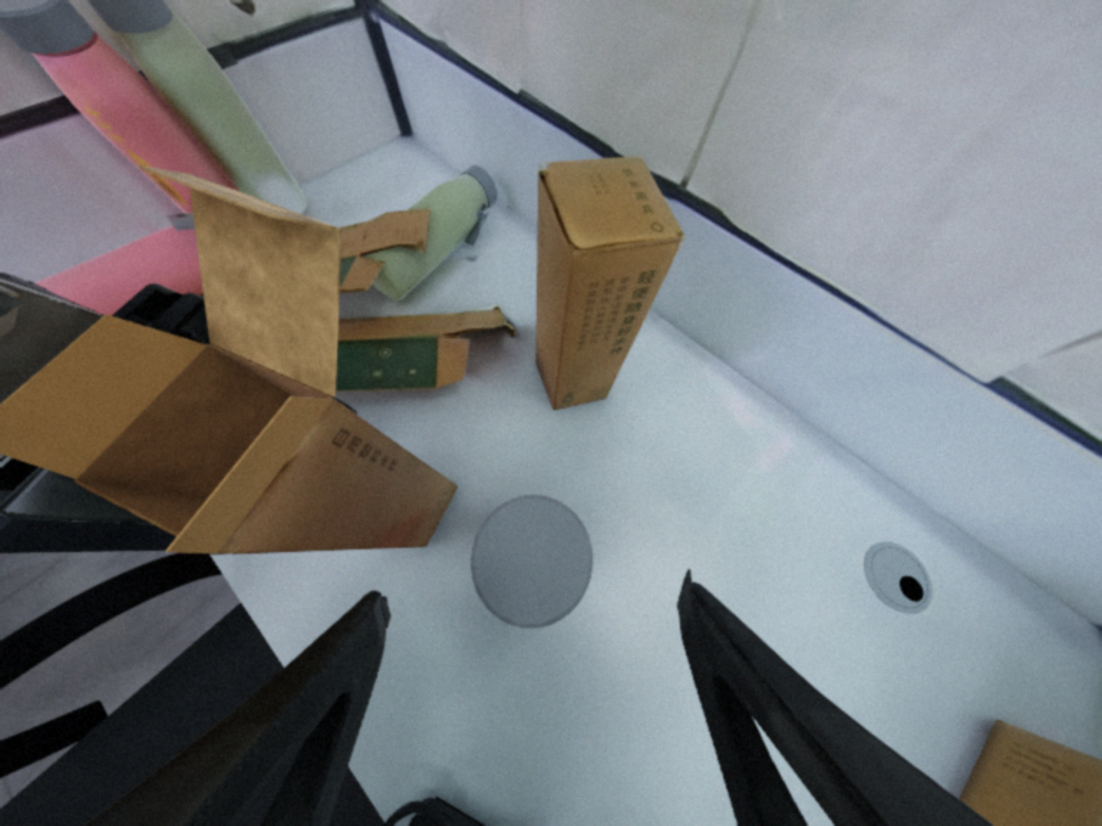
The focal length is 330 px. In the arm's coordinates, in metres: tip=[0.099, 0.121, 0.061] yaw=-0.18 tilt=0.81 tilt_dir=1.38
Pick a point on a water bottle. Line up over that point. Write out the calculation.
Water bottle: at (528, 549)
Going straight down, the gripper lands at: (536, 590)
Error right in the image ≈ -0.003 m
Error up in the image ≈ 0.013 m
Image right, in the arm's axes = (cos(yaw), sin(yaw)) = (cos(-0.18), sin(-0.18)) = (0.984, -0.179)
Image up, in the arm's axes = (-sin(yaw), cos(yaw)) = (0.179, 0.984)
Move = error right × image right + error up × image up = -0.003 × (0.984, -0.179) + 0.013 × (0.179, 0.984) = (-0.001, 0.013) m
Goal = tip + move = (0.099, 0.121) + (-0.001, 0.013) = (0.098, 0.134) m
Length of the move = √((-0.001)² + 0.013²) = 0.013 m
Lined up before the move (within 0.02 m)? 0.013 < 0.02, so yes
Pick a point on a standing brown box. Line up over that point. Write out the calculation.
Standing brown box: at (591, 245)
Going straight down, the gripper lands at: (536, 590)
Error right in the image ≈ 0.024 m
Error up in the image ≈ 0.151 m
Image right, in the arm's axes = (cos(yaw), sin(yaw)) = (cos(-0.18), sin(-0.18)) = (0.984, -0.179)
Image up, in the arm's axes = (-sin(yaw), cos(yaw)) = (0.179, 0.984)
Move = error right × image right + error up × image up = 0.024 × (0.984, -0.179) + 0.151 × (0.179, 0.984) = (0.051, 0.144) m
Goal = tip + move = (0.099, 0.121) + (0.051, 0.144) = (0.150, 0.265) m
Length of the move = √(0.051² + 0.144²) = 0.153 m
Lined up before the move (within 0.02 m)? 0.153 ≥ 0.02, so no
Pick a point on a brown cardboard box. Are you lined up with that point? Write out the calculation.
Brown cardboard box: at (271, 488)
Going straight down, the gripper lands at: (536, 590)
Error right in the image ≈ -0.091 m
Error up in the image ≈ 0.032 m
Image right, in the arm's axes = (cos(yaw), sin(yaw)) = (cos(-0.18), sin(-0.18)) = (0.984, -0.179)
Image up, in the arm's axes = (-sin(yaw), cos(yaw)) = (0.179, 0.984)
Move = error right × image right + error up × image up = -0.091 × (0.984, -0.179) + 0.032 × (0.179, 0.984) = (-0.084, 0.048) m
Goal = tip + move = (0.099, 0.121) + (-0.084, 0.048) = (0.015, 0.169) m
Length of the move = √((-0.084)² + 0.048²) = 0.097 m
Lined up (within 0.02 m)? 0.097 ≥ 0.02, so no
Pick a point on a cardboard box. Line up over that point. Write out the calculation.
Cardboard box: at (369, 354)
Going straight down, the gripper lands at: (536, 590)
Error right in the image ≈ -0.170 m
Error up in the image ≈ 0.190 m
Image right, in the arm's axes = (cos(yaw), sin(yaw)) = (cos(-0.18), sin(-0.18)) = (0.984, -0.179)
Image up, in the arm's axes = (-sin(yaw), cos(yaw)) = (0.179, 0.984)
Move = error right × image right + error up × image up = -0.170 × (0.984, -0.179) + 0.190 × (0.179, 0.984) = (-0.133, 0.217) m
Goal = tip + move = (0.099, 0.121) + (-0.133, 0.217) = (-0.034, 0.338) m
Length of the move = √((-0.133)² + 0.217²) = 0.255 m
Lined up before the move (within 0.02 m)? 0.255 ≥ 0.02, so no
